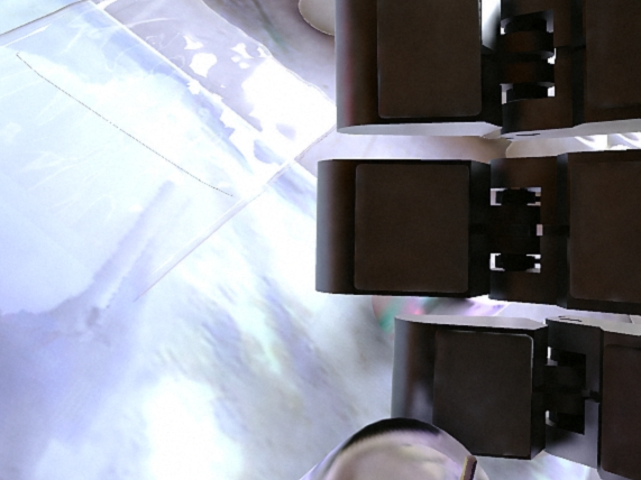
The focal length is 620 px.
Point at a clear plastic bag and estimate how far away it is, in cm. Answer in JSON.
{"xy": [101, 107], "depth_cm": 22.7}
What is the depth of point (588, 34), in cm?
11.6
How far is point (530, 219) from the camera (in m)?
0.13
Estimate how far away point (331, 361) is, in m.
0.21
